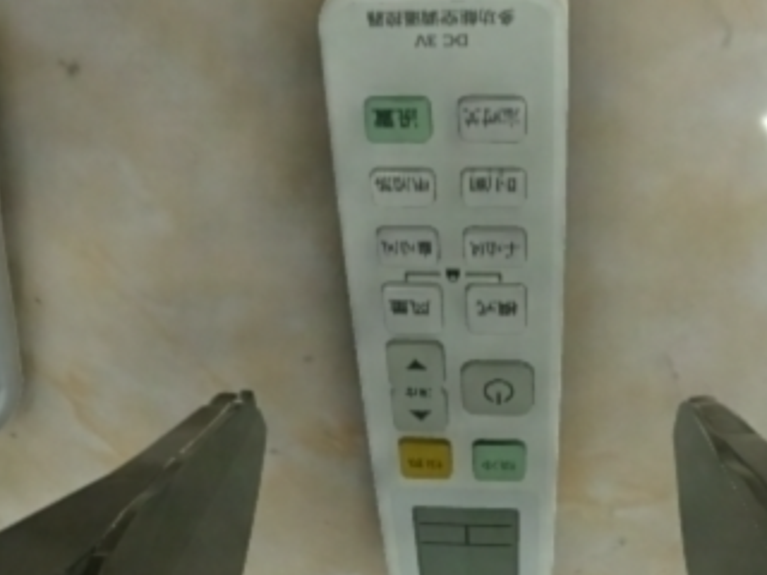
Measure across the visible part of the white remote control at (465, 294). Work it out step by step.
Actual size ≈ 3.5 cm
Edge pixels: (349, 294), (562, 294)
Apparent size = 562 - 349 = 213 px
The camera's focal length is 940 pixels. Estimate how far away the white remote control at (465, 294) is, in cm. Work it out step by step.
Distance from the camera = focal length × actual size / apparent size = 940 × 3.5 / 213 = 15.4 cm
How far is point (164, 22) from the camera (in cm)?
15.2
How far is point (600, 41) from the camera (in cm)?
14.9
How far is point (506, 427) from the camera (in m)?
0.168
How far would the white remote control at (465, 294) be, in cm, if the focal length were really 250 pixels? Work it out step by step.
Distance from the camera = focal length × actual size / apparent size = 250 × 3.5 / 213 = 4.1 cm
